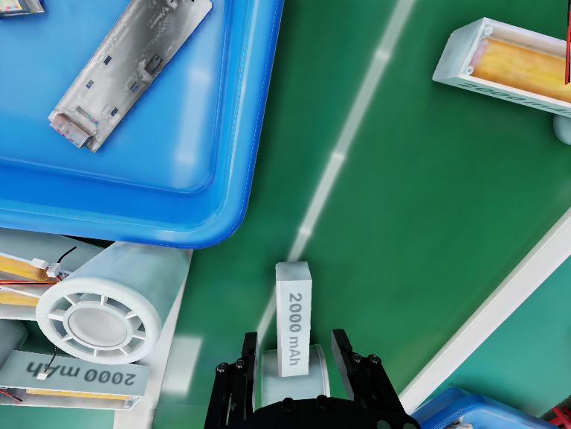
The spot at pixel (291, 116) from the circuit board seen at (147, 21), distance, in millimeters?
Approx. 82 mm.
Figure out the depth difference between the spot at pixel (291, 116) and the closer spot at pixel (71, 21)
(in millimeters)
Approx. 48 mm.
How far from the spot at pixel (551, 316) is the spot at pixel (99, 45), in millimeters?
Approx. 468 mm.
Give me the depth of the circuit board seen at (147, 21). (in millimeters)
Approx. 103 mm.
distance from camera to the spot at pixel (551, 316), in millimeters?
Approx. 278 mm.
How far apart are the spot at pixel (91, 132) and the spot at pixel (207, 139) in real space, point to point, in millimeters?
Approx. 55 mm.
